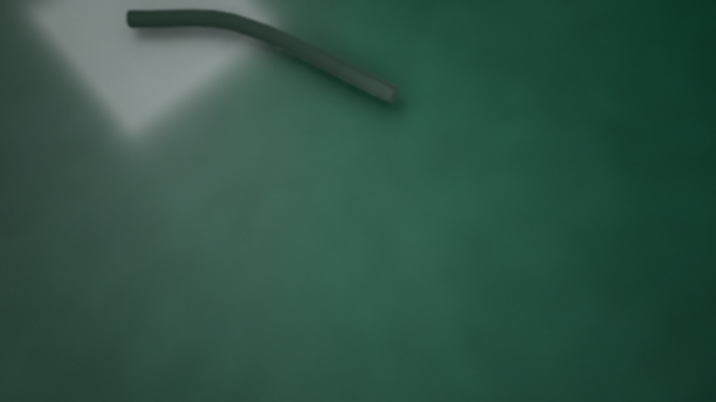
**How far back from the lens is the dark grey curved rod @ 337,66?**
Maybe 15.3 centimeters.

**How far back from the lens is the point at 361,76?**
Somewhere near 15.2 centimeters.

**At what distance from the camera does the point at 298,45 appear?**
Maybe 15.6 centimeters.

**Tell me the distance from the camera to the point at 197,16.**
The depth is 16.1 centimeters.

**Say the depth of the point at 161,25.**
Roughly 16.3 centimeters from the viewpoint.

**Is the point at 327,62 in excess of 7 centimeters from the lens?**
Yep.

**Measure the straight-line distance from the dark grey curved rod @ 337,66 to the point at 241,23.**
~2.9 centimeters

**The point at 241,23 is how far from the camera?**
About 16.0 centimeters.

